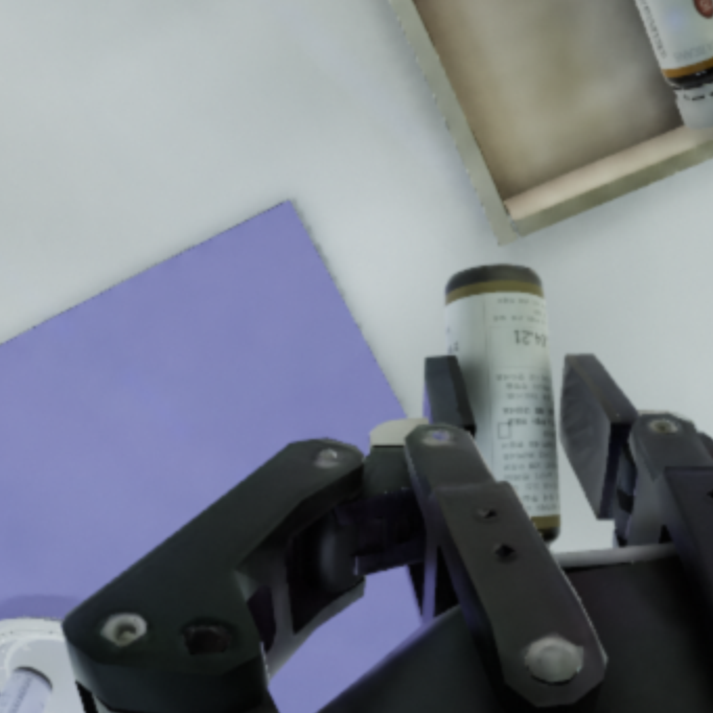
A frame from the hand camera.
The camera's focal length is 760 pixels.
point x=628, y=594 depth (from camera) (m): 0.089
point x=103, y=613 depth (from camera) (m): 0.084
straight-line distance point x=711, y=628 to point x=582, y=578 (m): 0.020
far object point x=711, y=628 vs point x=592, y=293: point x=592, y=293
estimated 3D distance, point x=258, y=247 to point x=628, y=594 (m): 0.192
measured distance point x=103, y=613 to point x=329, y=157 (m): 0.188
